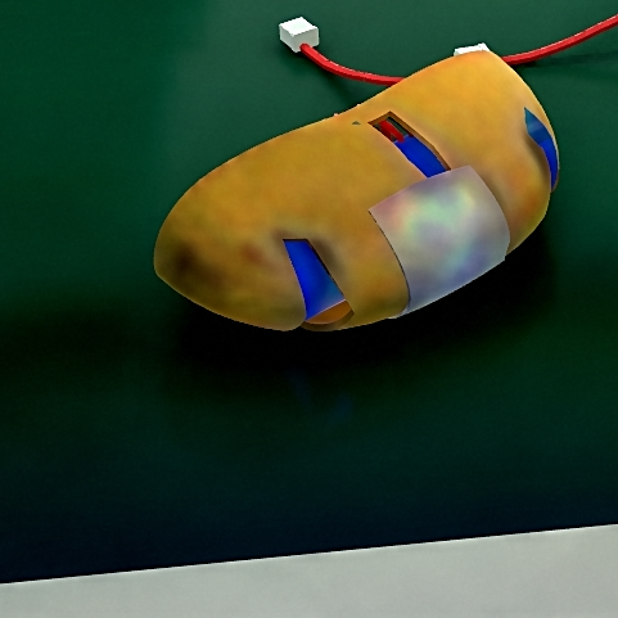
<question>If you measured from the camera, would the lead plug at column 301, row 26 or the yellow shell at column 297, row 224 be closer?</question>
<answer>The yellow shell</answer>
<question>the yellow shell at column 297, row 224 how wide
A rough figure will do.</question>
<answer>4 cm</answer>
